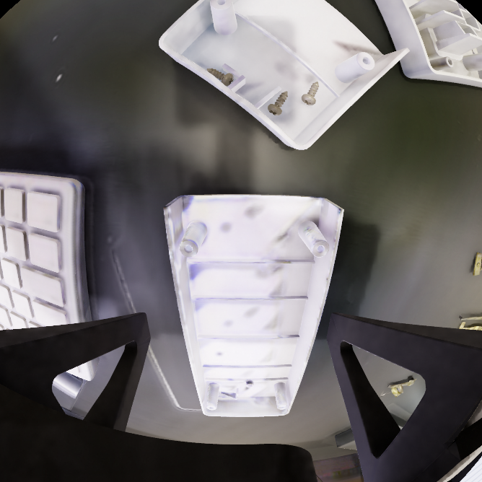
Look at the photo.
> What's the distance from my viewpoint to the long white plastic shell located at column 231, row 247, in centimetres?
9.7 cm, roughly.
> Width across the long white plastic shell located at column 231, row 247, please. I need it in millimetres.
61 mm wide.
